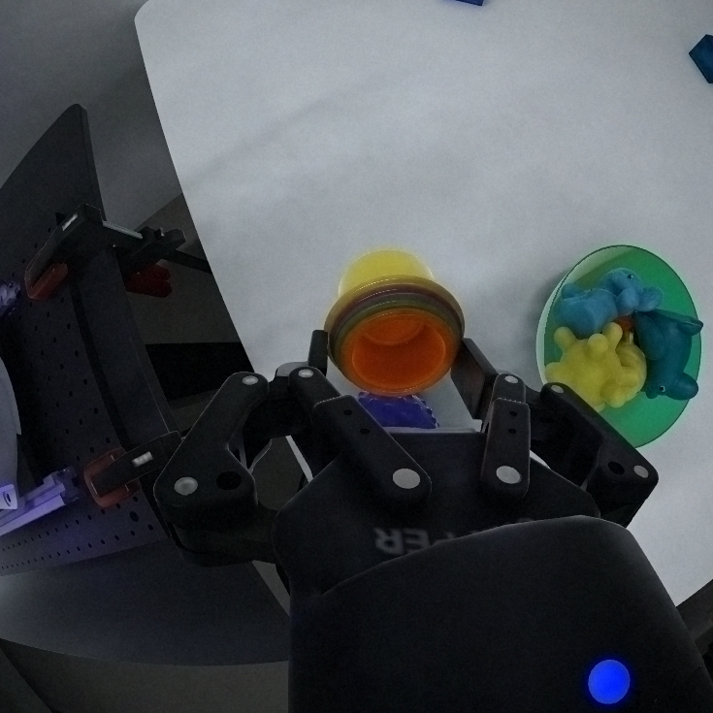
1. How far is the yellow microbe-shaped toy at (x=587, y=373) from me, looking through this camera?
20.6 cm
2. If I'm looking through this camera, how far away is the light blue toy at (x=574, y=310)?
22.7 cm
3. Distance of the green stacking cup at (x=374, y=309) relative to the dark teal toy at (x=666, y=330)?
22.6 cm
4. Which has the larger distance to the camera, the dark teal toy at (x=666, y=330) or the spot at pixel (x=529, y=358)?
the spot at pixel (x=529, y=358)
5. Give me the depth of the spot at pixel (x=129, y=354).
24.8 cm
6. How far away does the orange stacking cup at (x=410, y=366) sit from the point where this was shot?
18.0 cm
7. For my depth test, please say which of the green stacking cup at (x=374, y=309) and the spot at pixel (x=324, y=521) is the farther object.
the green stacking cup at (x=374, y=309)
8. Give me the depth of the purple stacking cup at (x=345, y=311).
14.9 cm
